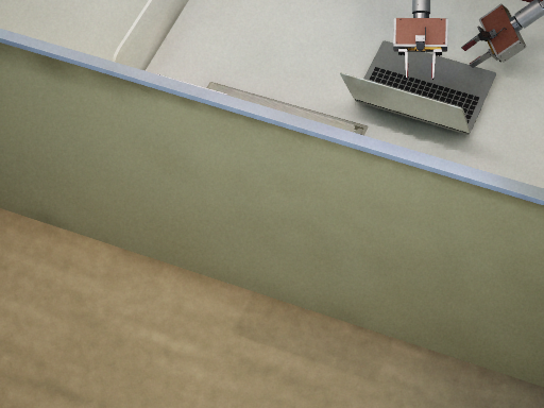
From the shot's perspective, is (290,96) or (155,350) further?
(155,350)

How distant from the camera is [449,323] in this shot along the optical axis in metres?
4.715

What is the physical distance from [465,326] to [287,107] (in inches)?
34.86

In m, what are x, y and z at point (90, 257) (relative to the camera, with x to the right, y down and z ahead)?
(-0.616, 0.183, 5.186)

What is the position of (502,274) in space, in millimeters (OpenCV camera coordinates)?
(658, 202, 4364)

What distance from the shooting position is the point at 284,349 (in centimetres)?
494.3

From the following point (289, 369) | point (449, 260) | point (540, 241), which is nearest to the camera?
point (540, 241)

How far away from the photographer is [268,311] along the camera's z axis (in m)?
5.023

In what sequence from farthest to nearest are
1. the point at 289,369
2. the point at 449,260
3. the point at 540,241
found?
1. the point at 289,369
2. the point at 449,260
3. the point at 540,241

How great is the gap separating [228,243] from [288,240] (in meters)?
0.254

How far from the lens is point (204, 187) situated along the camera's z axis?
463.7 cm

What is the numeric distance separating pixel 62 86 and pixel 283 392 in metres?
1.207

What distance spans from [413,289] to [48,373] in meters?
1.234

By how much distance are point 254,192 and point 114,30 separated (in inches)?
27.75

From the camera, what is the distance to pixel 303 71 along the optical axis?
4615 millimetres

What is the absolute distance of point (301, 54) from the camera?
4652 mm

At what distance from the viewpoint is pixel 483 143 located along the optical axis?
4.424 m

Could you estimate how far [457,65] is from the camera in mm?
4577

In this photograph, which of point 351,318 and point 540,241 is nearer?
point 540,241

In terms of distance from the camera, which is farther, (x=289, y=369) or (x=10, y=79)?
(x=289, y=369)

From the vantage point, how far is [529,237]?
4.153 metres

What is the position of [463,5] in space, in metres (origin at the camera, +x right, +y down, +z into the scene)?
(0.593, -0.613, 4.718)

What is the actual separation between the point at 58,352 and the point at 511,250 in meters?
1.597
